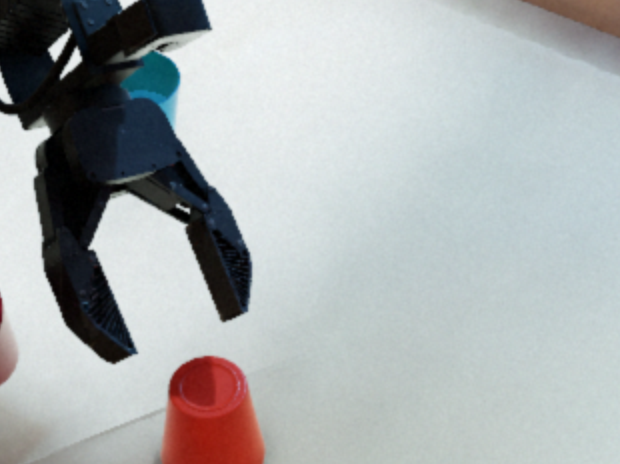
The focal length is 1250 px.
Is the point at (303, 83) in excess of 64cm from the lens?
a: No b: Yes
b
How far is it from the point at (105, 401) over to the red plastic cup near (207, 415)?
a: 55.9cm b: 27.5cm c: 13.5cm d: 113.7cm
c
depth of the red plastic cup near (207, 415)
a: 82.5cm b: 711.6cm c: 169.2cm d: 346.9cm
a
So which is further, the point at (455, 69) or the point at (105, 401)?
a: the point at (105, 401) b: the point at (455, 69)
b
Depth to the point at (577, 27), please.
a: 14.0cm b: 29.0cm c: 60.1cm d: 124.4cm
d
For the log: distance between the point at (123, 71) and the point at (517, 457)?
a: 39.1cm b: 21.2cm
a
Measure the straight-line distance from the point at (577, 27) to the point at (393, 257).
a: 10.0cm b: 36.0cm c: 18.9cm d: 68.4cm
b
